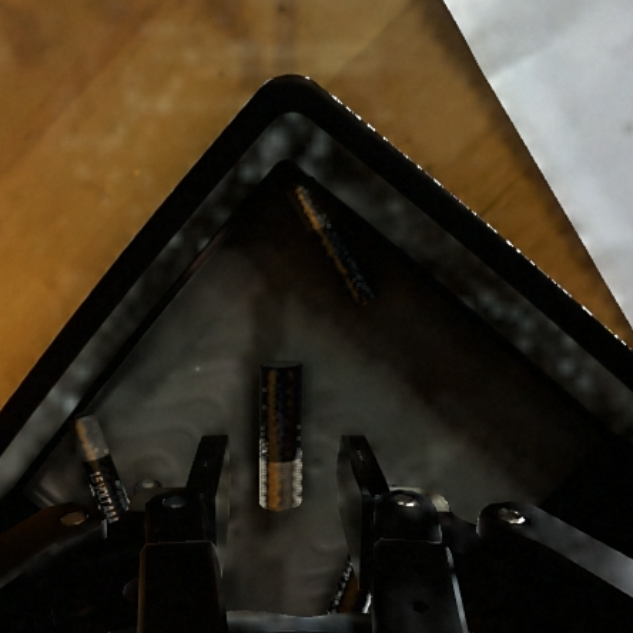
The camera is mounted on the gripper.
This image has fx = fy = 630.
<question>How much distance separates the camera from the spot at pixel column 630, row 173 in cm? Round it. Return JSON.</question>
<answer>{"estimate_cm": 22}</answer>
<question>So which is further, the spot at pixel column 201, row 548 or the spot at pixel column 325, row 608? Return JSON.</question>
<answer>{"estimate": "spot at pixel column 325, row 608"}</answer>
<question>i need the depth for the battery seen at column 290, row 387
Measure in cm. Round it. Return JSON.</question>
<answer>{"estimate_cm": 20}</answer>
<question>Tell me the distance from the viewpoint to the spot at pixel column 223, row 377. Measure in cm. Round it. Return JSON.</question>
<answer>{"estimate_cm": 21}</answer>
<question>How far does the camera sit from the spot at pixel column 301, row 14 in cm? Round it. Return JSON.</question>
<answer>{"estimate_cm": 19}</answer>
